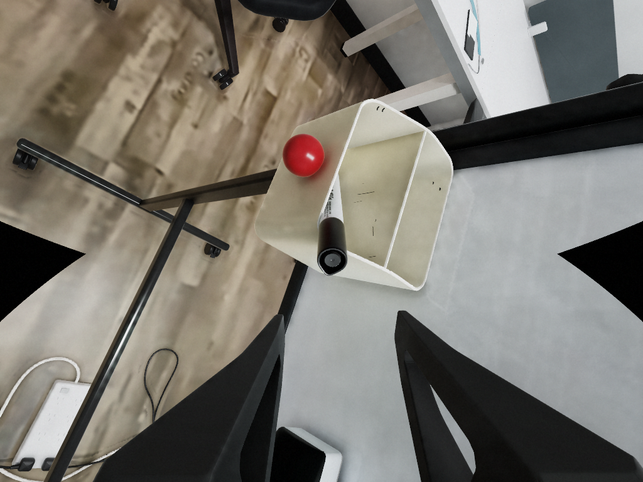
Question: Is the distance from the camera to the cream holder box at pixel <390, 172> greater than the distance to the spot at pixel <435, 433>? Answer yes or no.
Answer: yes

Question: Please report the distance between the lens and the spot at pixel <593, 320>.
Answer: 18.3 cm

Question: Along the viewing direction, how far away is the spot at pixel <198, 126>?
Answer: 113.3 cm

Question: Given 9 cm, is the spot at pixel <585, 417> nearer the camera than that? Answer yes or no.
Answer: no

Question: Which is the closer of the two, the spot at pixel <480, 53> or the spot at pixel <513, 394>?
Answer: the spot at pixel <513, 394>

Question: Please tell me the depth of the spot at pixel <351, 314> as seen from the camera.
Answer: 29.4 cm

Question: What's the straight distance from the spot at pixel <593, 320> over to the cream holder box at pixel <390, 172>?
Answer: 15.9 cm

